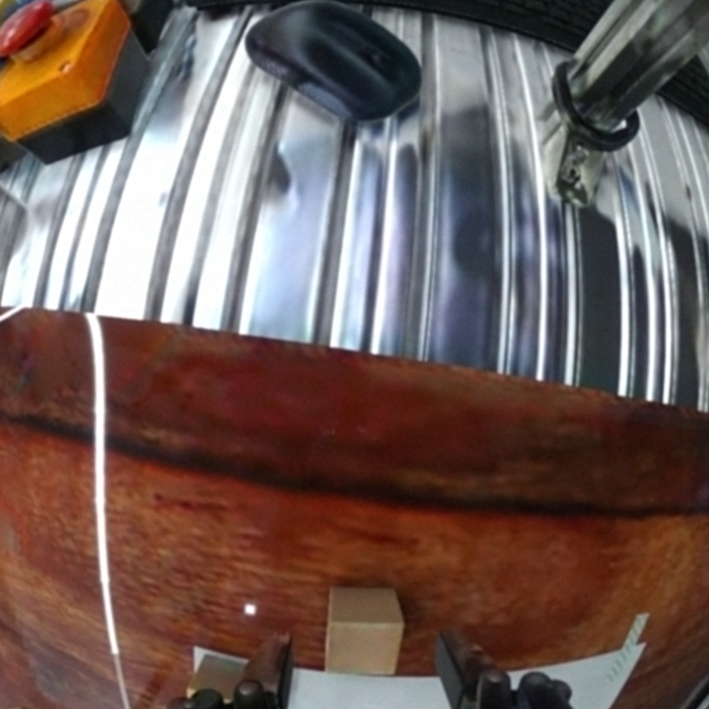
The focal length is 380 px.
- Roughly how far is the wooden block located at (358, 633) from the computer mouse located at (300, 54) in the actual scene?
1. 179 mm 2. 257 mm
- 2
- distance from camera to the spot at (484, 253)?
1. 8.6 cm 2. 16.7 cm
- 2
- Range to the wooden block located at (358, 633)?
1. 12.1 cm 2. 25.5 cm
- 1
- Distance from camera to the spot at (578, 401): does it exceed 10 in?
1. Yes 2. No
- 2
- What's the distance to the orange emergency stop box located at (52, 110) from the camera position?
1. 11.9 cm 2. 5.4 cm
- 1
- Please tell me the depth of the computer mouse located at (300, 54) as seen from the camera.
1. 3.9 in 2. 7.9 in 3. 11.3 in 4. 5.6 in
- 4
